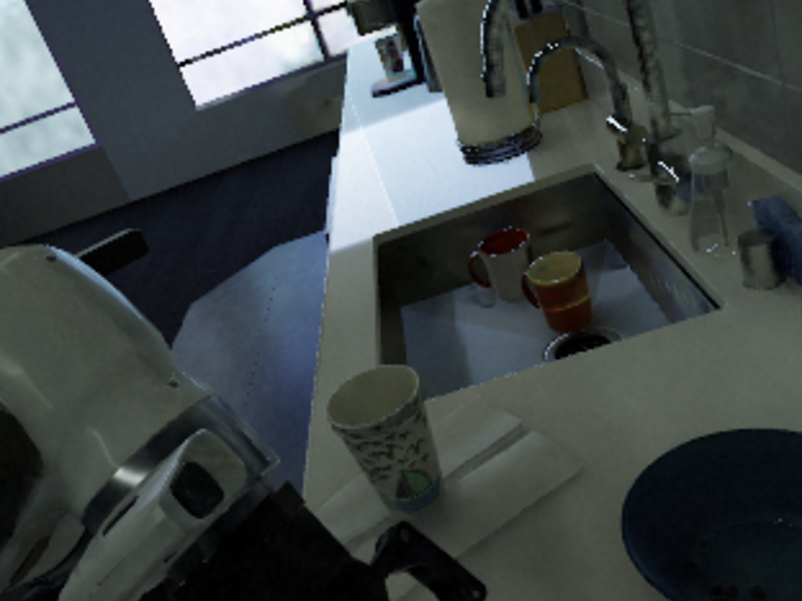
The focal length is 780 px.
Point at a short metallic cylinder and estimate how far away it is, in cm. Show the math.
Location: (754, 268)
Opposite edges: (756, 229), (766, 290)
Size in the image = sqrt((766 - 756)**2 + (290 - 229)**2) = 62 px
Actual size ~ 6.7 cm
Distance from the camera = focal length * actual size / size in the image = 780 * 6.7 / 62 = 84.3 cm
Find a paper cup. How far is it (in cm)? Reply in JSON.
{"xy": [415, 489], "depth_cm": 69.8}
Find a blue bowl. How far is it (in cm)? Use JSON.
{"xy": [723, 496], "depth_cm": 59.8}
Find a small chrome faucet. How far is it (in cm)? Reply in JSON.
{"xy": [623, 129], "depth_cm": 122.3}
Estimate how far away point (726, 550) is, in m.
0.58
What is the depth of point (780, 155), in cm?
87.5
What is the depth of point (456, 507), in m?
0.71
